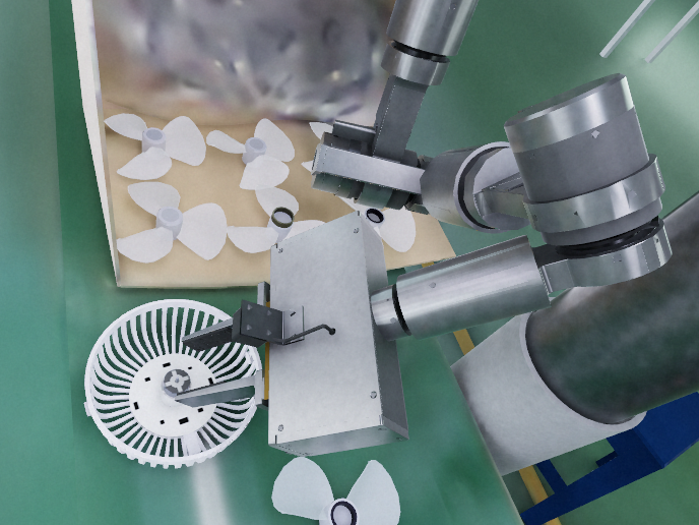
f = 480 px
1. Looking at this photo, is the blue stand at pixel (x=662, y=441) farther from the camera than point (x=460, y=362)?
yes
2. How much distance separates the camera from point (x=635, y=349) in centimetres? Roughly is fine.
44 cm
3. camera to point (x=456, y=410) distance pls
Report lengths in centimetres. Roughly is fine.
58 cm
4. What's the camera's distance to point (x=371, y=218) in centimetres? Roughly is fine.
68 cm
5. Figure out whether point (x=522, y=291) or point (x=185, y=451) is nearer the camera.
point (x=522, y=291)
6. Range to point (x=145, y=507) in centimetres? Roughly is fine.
40 cm
